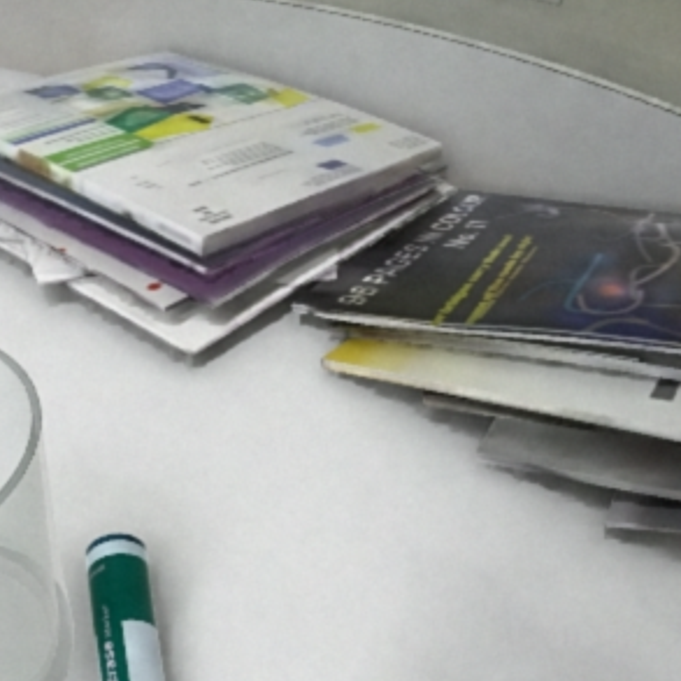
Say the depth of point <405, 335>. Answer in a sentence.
The distance between the lens and point <405, 335> is 32.5 cm.
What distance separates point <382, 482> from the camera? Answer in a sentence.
Relative to the camera, point <382, 482> sits at a depth of 28.0 cm.
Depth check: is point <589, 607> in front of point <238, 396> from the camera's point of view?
yep
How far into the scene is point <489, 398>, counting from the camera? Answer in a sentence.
The estimated depth of point <489, 398> from the camera is 28.3 cm.
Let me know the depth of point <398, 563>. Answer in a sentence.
The camera's distance to point <398, 563> comes out to 24.9 cm.
